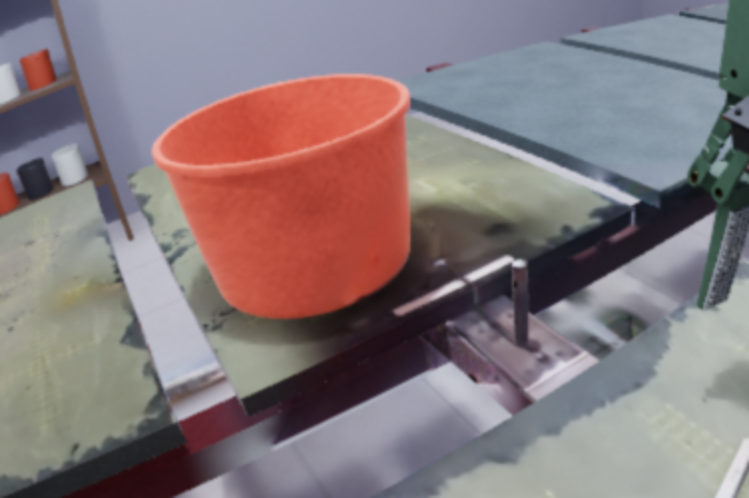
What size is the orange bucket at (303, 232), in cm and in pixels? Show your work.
Physical span: about 18.3 cm
Edges: (189, 226), (408, 171)
Apparent span = sqrt((408 - 189)^2 + (226 - 171)^2) = 226 px
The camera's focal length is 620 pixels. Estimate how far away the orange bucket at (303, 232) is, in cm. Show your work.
Distance = focal length * physical span / apparent span = 620 * 18.3 / 226 = 50.2 cm
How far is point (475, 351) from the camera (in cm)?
47.9
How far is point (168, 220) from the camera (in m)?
0.726
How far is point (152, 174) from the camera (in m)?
0.882
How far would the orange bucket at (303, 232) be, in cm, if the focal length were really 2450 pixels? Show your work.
Distance = focal length * physical span / apparent span = 2450 * 18.3 / 226 = 198.4 cm
